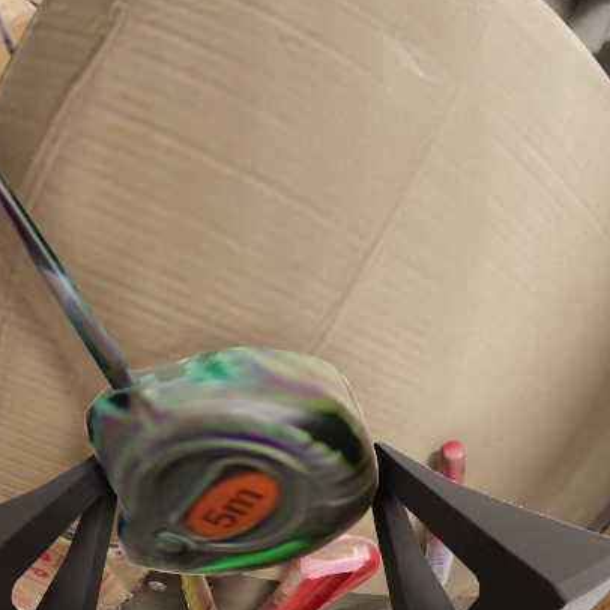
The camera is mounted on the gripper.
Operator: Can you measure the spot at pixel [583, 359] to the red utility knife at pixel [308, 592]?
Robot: Approximately 0.177 m.
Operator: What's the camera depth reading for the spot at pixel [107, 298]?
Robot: Approximately 0.099 m.
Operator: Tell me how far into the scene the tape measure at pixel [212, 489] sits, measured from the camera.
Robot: Approximately 0.079 m.
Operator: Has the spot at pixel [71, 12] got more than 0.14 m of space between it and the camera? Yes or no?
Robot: No.
